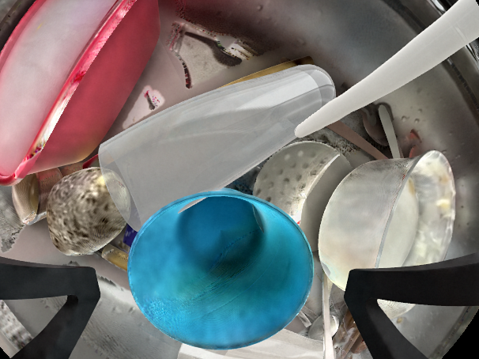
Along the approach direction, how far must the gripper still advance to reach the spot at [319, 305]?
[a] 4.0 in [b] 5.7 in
a
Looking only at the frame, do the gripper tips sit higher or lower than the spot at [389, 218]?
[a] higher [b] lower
b
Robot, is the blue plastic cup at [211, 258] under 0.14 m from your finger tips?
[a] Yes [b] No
a
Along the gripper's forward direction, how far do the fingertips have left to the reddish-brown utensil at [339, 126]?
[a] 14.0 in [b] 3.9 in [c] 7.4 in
b
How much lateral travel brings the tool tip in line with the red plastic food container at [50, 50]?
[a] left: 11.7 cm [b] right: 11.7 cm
a
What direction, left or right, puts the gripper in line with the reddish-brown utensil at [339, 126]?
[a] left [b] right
b
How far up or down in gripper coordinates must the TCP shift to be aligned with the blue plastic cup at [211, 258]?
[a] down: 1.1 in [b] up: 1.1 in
a
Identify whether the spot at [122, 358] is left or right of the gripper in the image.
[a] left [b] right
a
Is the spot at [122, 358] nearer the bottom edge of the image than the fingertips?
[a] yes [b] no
a
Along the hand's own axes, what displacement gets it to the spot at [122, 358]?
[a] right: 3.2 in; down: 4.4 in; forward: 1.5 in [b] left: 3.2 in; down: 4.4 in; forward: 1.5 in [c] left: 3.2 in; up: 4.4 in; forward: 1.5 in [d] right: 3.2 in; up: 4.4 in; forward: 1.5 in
b
